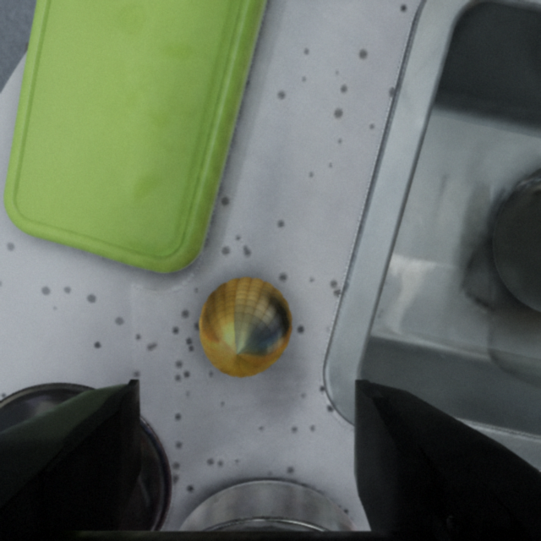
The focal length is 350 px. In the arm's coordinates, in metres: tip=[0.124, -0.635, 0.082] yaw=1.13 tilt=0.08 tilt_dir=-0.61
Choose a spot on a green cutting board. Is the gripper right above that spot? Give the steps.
Green cutting board: at (155, 72)
Where the gripper would land: (255, 374)
Offset right in the image ≈ -0.037 m
Offset up in the image ≈ 0.103 m
Image right, in the arm's axes = (cos(yaw), sin(yaw)) = (cos(1.13), sin(1.13)) = (0.427, 0.904)
Image up, in the arm's axes = (-sin(yaw), cos(yaw)) = (-0.904, 0.427)
Move = offset right × image right + offset up × image up = -0.037 × (0.427, 0.904) + 0.103 × (-0.904, 0.427) = (-0.109, 0.011) m
Target = tip + move = (0.124, -0.635) + (-0.109, 0.011) = (0.015, -0.624) m
Distance to move = √((-0.109)² + 0.011²) = 0.110 m
Lined up (within 0.02 m)? 0.110 ≥ 0.02, so no
